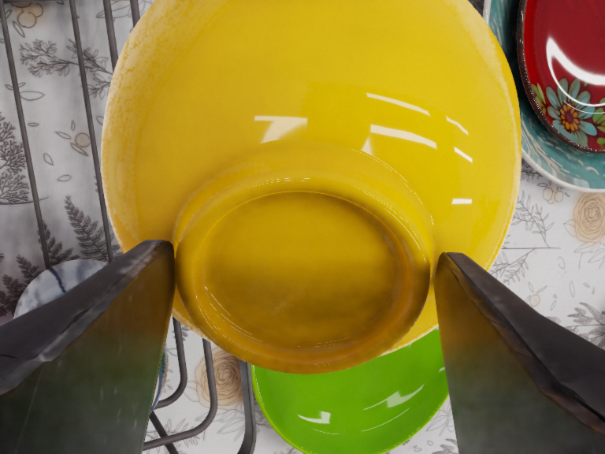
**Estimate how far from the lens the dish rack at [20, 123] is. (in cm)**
32.4cm

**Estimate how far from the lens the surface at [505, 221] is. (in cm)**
16.2cm

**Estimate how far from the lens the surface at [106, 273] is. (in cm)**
11.9cm

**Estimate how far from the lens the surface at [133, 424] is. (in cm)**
12.3cm

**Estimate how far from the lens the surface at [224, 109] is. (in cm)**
13.8cm

